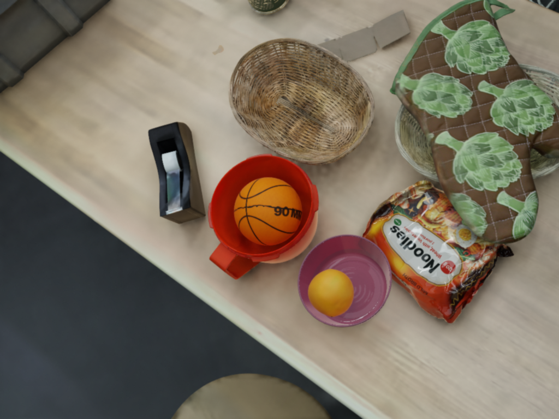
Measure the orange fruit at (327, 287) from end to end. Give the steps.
True size ≈ 5.8 cm
Edges: (315, 276), (348, 308)
Apparent size = √((348 − 315)² + (308 − 276)²) = 46 px
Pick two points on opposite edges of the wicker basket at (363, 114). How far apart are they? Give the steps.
True size ≈ 16.2 cm
Edges: (273, 151), (328, 50)
Apparent size = √((328 − 273)² + (151 − 50)²) = 115 px
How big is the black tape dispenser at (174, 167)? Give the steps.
True size ≈ 14.1 cm
Edges: (167, 124), (184, 222)
Apparent size = √((184 − 167)² + (222 − 124)²) = 99 px
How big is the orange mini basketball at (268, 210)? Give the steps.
True size ≈ 8.8 cm
Edges: (244, 235), (292, 187)
Apparent size = √((292 − 244)² + (235 − 187)²) = 68 px
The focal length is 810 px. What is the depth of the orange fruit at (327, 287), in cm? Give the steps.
Distance = focal length × true size / apparent size = 810 × 5.8 / 46 = 102.1 cm
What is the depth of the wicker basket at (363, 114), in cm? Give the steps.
Distance = focal length × true size / apparent size = 810 × 16.2 / 115 = 114.1 cm
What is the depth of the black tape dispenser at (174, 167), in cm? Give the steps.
Distance = focal length × true size / apparent size = 810 × 14.1 / 99 = 115.4 cm
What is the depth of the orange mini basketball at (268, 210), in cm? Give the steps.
Distance = focal length × true size / apparent size = 810 × 8.8 / 68 = 104.8 cm
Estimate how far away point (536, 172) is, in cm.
98.9
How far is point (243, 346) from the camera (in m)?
2.133
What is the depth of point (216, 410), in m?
1.391
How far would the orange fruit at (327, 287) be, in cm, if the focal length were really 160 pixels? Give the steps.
Distance = focal length × true size / apparent size = 160 × 5.8 / 46 = 20.2 cm
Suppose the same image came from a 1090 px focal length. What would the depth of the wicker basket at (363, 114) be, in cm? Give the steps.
Distance = focal length × true size / apparent size = 1090 × 16.2 / 115 = 153.5 cm
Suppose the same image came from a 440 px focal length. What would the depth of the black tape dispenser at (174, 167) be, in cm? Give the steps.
Distance = focal length × true size / apparent size = 440 × 14.1 / 99 = 62.7 cm
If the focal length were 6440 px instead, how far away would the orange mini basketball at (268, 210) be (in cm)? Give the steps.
Distance = focal length × true size / apparent size = 6440 × 8.8 / 68 = 833.4 cm
